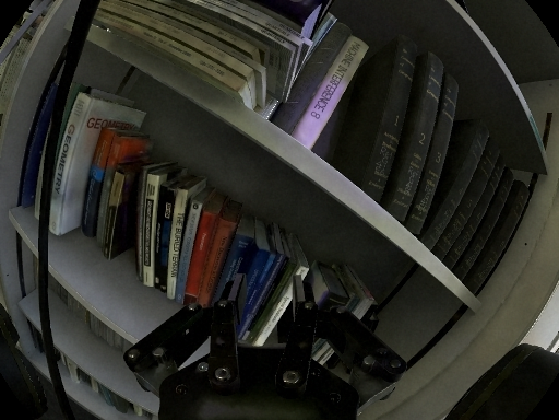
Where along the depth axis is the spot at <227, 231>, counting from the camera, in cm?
38.1 cm.

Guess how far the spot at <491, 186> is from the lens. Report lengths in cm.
31.3 cm.

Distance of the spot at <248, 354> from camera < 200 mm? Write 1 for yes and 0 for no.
1

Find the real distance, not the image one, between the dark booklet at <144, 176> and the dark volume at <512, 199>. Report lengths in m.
0.763 m.

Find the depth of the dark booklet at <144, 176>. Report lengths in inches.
13.3 in.

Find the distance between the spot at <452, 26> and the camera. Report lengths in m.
0.203 m.

